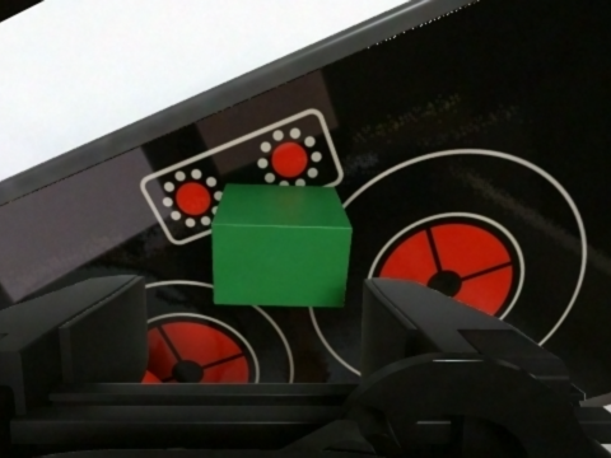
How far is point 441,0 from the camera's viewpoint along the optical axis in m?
0.13

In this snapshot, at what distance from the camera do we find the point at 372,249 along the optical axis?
0.16 meters

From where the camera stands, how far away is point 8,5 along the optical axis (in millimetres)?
590

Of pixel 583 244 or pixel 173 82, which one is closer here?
pixel 173 82

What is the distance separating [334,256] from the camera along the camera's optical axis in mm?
118

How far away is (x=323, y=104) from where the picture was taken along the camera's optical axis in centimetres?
13.8

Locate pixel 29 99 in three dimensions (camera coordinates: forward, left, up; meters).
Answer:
(0.134, 0.092, 0.043)

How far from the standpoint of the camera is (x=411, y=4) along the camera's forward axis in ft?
0.42

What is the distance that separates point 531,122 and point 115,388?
146mm

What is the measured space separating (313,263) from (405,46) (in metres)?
0.07

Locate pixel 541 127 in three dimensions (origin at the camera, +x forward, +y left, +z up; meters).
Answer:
(0.147, -0.079, 0.034)

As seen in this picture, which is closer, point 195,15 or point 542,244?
point 195,15

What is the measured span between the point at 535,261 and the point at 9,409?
17.1 centimetres

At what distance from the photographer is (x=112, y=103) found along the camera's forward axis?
137 millimetres

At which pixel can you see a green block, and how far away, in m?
[292, 260], 0.118 m

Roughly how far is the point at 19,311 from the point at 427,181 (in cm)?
12.7

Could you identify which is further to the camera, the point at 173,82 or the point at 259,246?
the point at 173,82

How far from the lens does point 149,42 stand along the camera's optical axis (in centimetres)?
13.1
